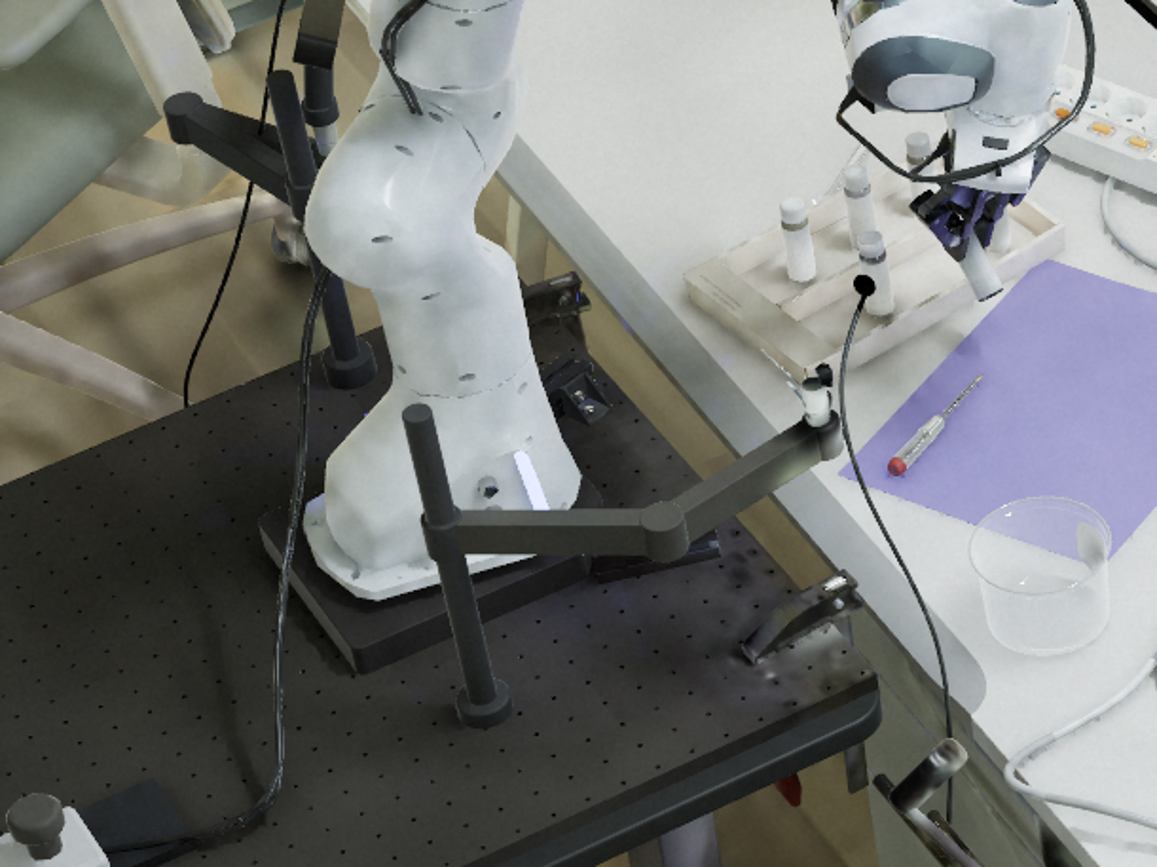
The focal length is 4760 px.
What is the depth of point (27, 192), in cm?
483.1
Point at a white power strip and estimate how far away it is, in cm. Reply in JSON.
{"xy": [1137, 147], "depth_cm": 413.1}
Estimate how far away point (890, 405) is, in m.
3.98
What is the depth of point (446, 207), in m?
3.54
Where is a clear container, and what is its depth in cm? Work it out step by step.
Location: (1065, 594)
Endpoints: (1039, 497), (1039, 655)
Size in pixels = 655 - 497 = 158 px
True size: about 13.0 cm
Distance = focal length * true size / size in pixels = 4760 * 13.0 / 158 = 391.6 cm
